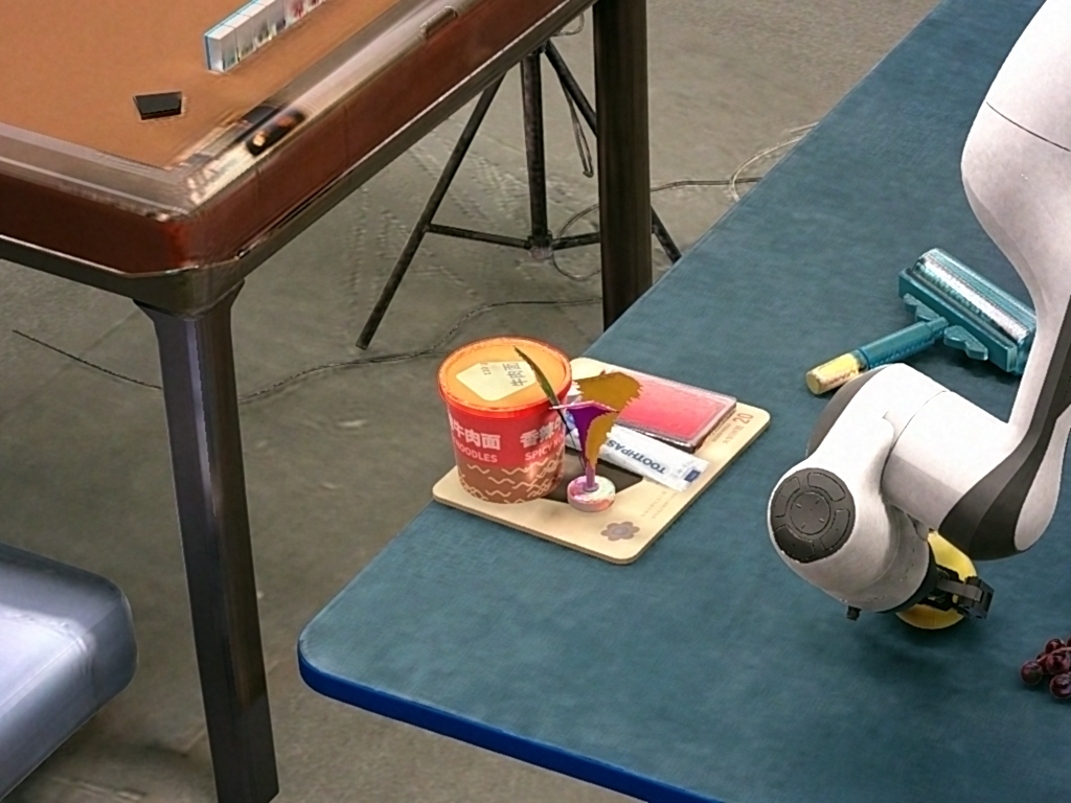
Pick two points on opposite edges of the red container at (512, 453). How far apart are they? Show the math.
True size: about 9.6 cm
Opposite edges: (455, 452), (563, 455)
Size in the image = sqrt((563 - 455)^2 + (455 - 452)^2) = 108 px
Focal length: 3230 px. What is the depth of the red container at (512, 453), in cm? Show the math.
Depth = focal length * true size / size in the image = 3230 * 9.6 / 108 = 287.1 cm
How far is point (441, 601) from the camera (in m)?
2.749
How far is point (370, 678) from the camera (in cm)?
266.5
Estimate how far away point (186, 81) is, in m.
3.556
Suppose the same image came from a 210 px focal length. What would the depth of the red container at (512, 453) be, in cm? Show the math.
Depth = focal length * true size / size in the image = 210 * 9.6 / 108 = 18.7 cm
